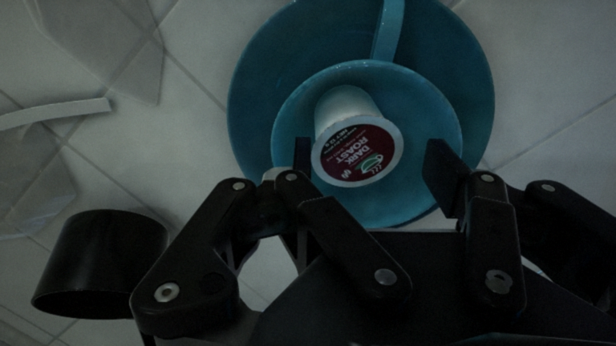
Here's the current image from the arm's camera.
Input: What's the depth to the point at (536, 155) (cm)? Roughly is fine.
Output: 24 centimeters
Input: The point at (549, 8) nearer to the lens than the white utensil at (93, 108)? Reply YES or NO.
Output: YES
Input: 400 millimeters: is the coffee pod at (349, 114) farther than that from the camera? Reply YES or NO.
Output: NO
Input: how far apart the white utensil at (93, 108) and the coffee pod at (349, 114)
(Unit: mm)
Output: 178 millimeters
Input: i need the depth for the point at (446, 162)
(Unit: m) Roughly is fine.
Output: 0.14 meters
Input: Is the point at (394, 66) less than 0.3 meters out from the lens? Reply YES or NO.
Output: YES
